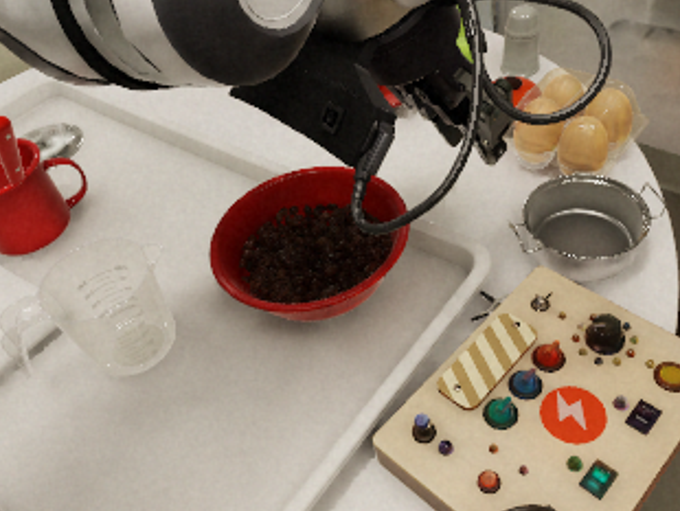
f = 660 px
> camera to the red mug at <36, 200> distance pls
63.3 cm
> camera to the red bowl at <316, 191> distance pls
59.5 cm
> camera to the wooden board at <613, 426> distance pls
41.1 cm
> camera to the silver pot at <564, 209> distance pls
58.1 cm
> camera to the clear measuring cup at <119, 277> distance pls
55.0 cm
